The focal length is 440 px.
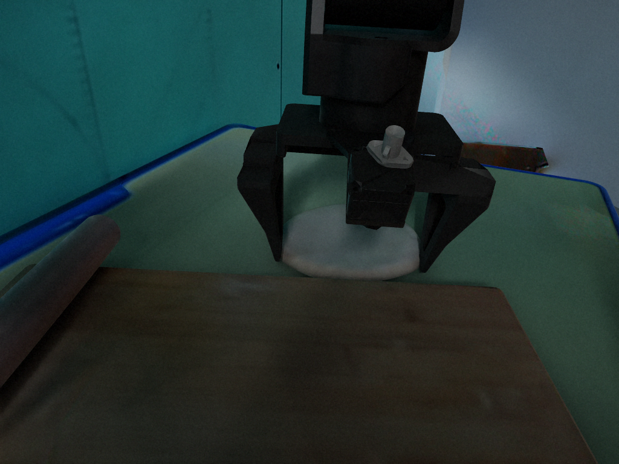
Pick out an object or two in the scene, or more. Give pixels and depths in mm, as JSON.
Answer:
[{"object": "rolling pin", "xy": [70, 273], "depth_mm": 239}]

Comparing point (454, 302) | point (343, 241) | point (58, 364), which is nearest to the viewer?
point (58, 364)

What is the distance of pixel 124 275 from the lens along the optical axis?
0.900ft

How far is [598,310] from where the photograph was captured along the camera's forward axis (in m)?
0.287

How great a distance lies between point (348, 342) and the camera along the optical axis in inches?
9.04

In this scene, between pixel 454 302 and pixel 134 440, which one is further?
pixel 454 302

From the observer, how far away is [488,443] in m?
0.181

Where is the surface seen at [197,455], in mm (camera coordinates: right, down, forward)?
(-44, 87, 173)

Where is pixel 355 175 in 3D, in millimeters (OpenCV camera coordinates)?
(18, -22, 174)

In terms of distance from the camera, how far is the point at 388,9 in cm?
21.4

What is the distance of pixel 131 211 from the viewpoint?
0.384m

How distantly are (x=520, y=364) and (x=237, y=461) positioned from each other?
0.471 feet

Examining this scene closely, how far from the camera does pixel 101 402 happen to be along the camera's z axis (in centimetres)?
19.3

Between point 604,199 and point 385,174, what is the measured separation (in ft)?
1.213

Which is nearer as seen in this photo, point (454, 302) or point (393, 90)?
point (393, 90)

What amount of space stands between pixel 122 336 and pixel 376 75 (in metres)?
0.184

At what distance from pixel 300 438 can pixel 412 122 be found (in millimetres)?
172

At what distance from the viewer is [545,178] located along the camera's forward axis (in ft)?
1.575
